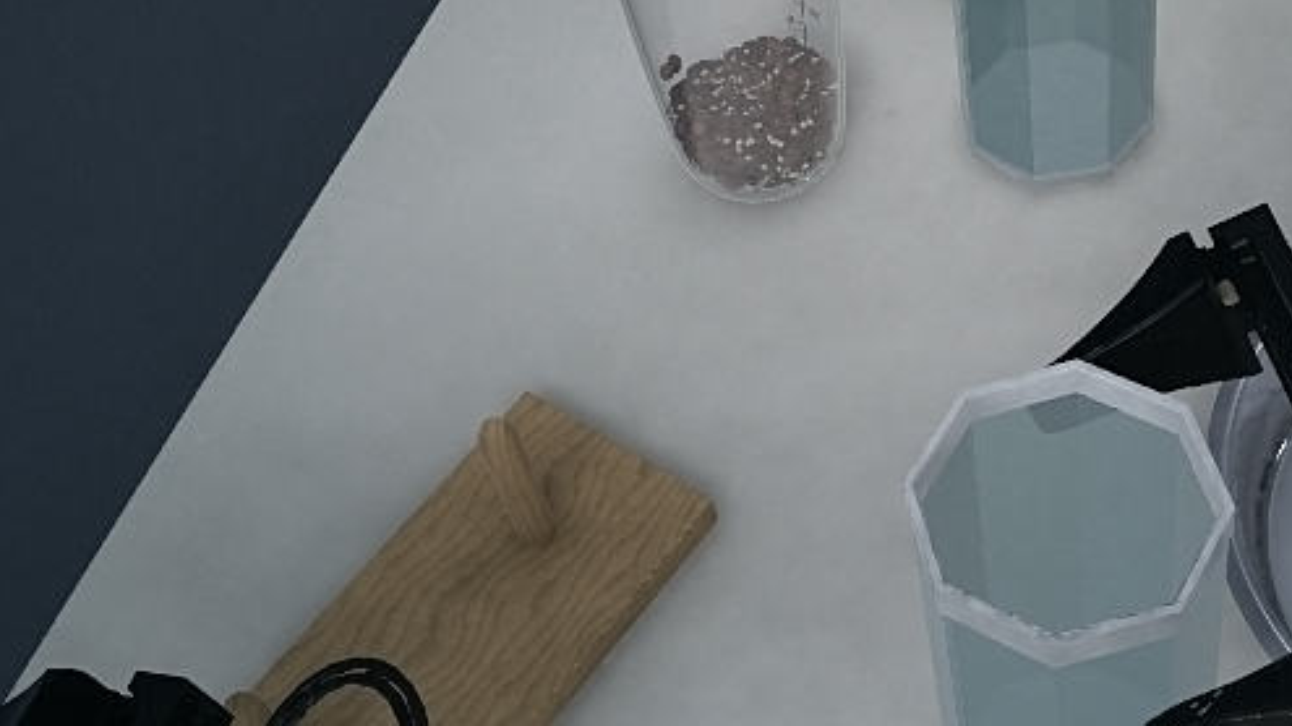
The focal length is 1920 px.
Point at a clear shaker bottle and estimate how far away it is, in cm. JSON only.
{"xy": [771, 103], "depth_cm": 74.7}
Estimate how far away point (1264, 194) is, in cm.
77.6
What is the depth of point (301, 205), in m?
1.49
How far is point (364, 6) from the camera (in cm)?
149.8
